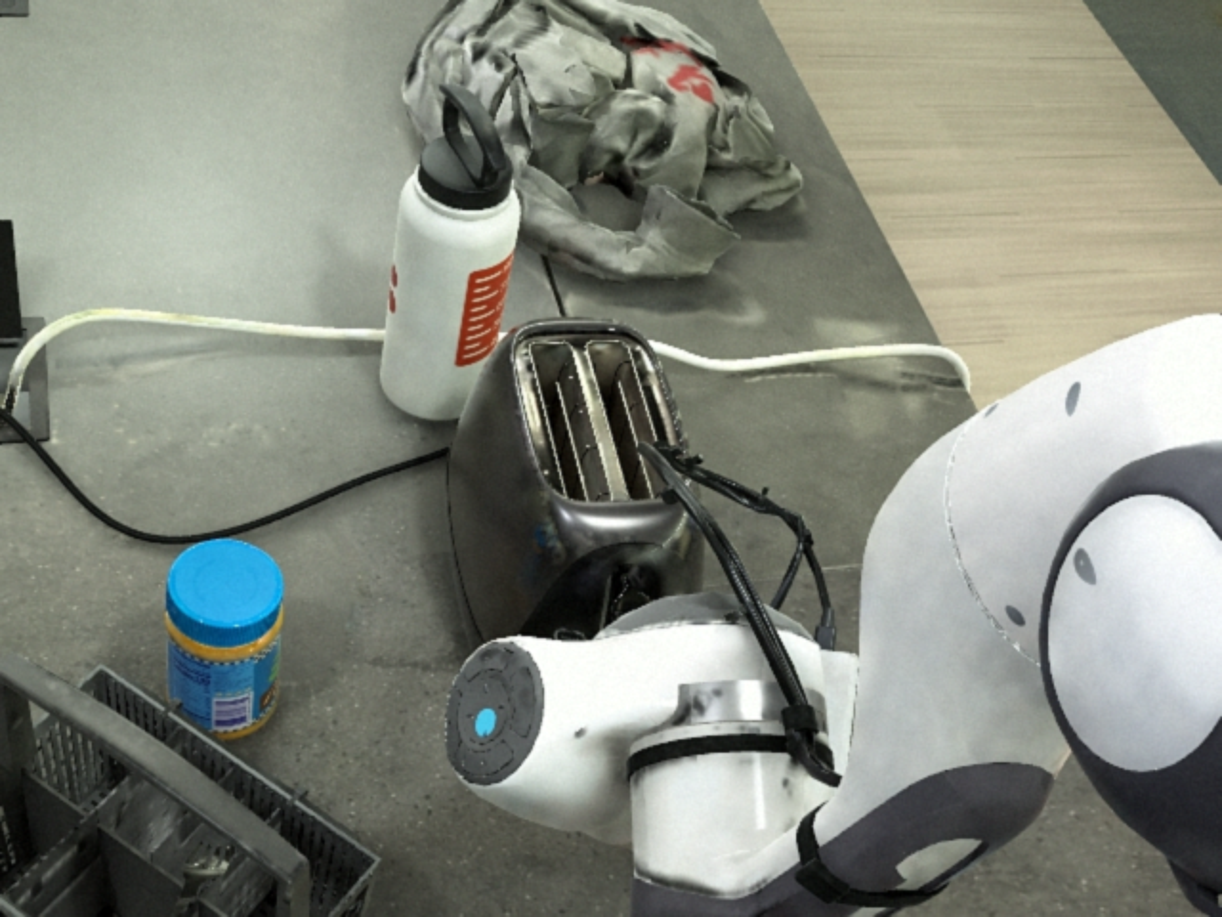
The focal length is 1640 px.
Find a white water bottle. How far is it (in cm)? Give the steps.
Position in the image: (434, 354)
Edges: (389, 288), (503, 304)
Size in pixels = √((503 - 389)² + (304 - 288)²) = 115 px
True size ≈ 8.9 cm
Distance = focal length · true size / size in pixels = 1640 · 8.9 / 115 = 126.9 cm
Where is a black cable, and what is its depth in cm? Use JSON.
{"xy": [102, 516], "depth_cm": 121.2}
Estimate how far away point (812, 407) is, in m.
1.445
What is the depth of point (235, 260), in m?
1.430
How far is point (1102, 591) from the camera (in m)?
0.405
